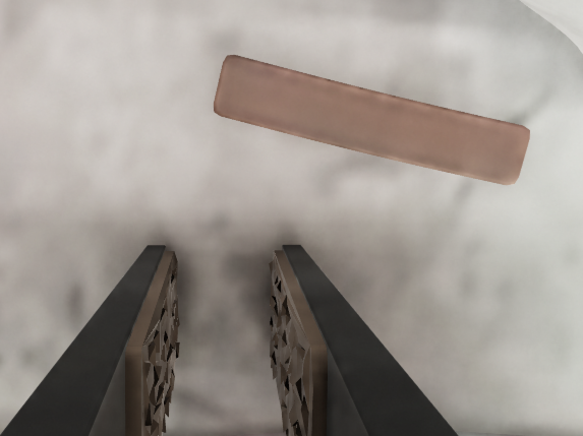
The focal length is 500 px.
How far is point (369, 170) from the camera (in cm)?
10.5
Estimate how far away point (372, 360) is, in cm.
5.7
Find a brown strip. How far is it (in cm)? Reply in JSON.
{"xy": [240, 86], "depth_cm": 10.2}
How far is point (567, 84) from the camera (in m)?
0.10
